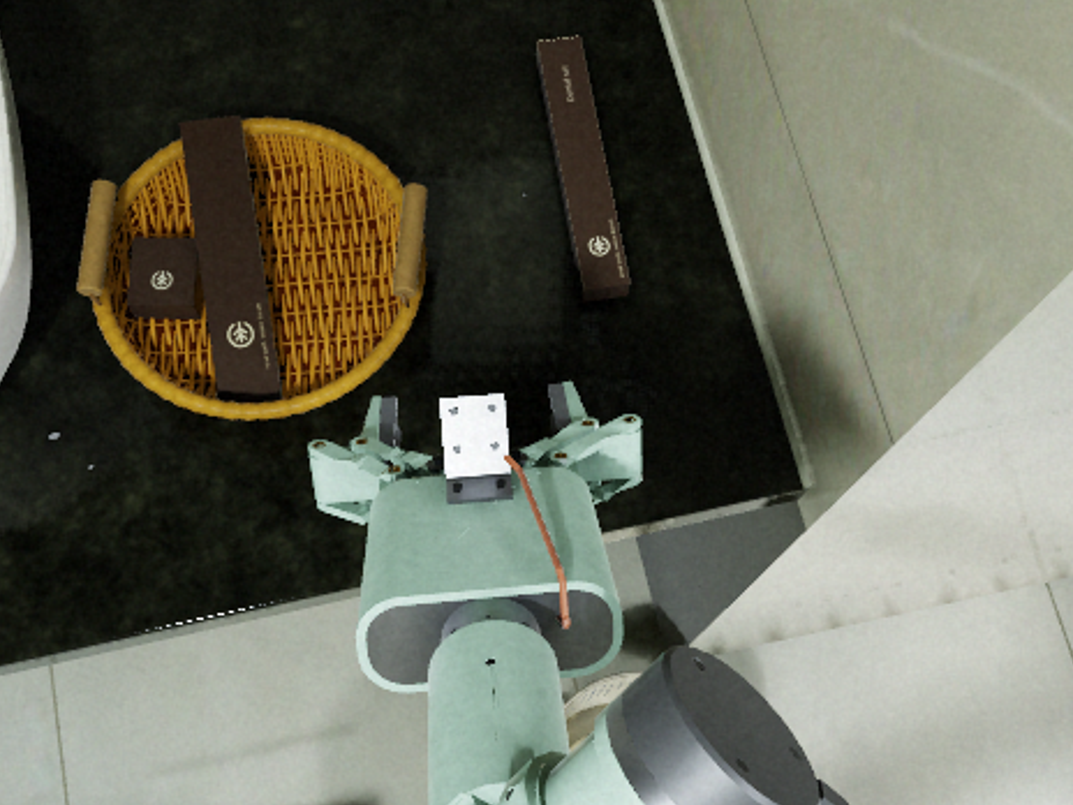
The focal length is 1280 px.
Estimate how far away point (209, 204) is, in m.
0.82
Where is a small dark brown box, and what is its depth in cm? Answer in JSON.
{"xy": [179, 276], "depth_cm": 81.6}
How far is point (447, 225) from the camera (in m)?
0.87
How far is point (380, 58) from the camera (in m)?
0.91
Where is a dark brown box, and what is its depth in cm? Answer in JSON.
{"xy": [248, 299], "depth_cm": 81.2}
